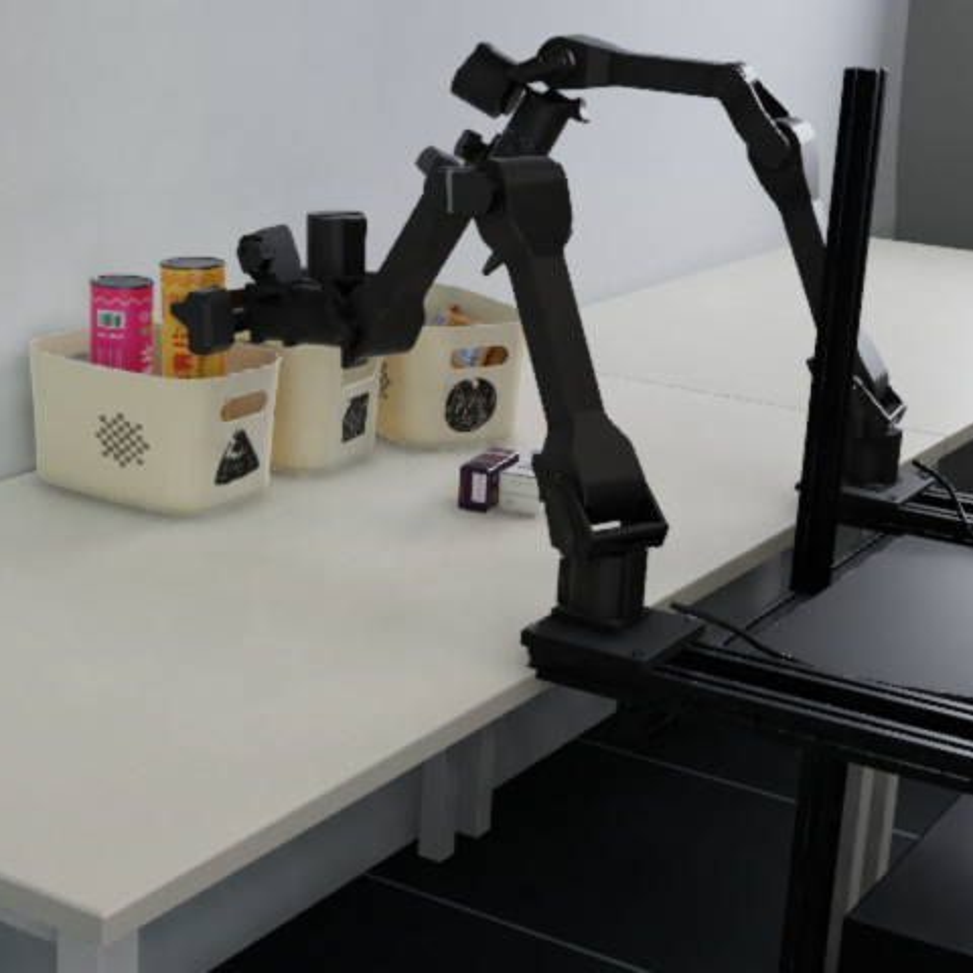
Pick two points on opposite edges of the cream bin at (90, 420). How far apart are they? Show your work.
Physical size ≈ 24.8 cm
Edge pixels: (34, 407), (271, 431)
Size in pixels = √((271 - 34)² + (431 - 407)²) = 238 px
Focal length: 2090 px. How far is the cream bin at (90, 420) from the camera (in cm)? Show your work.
Depth = focal length × physical size / size in pixels = 2090 × 24.8 / 238 = 217.8 cm
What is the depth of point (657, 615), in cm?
177.9
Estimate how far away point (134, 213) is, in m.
2.334
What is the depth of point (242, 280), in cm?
251.7
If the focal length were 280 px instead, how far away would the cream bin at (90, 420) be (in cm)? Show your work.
Depth = focal length × physical size / size in pixels = 280 × 24.8 / 238 = 29.2 cm
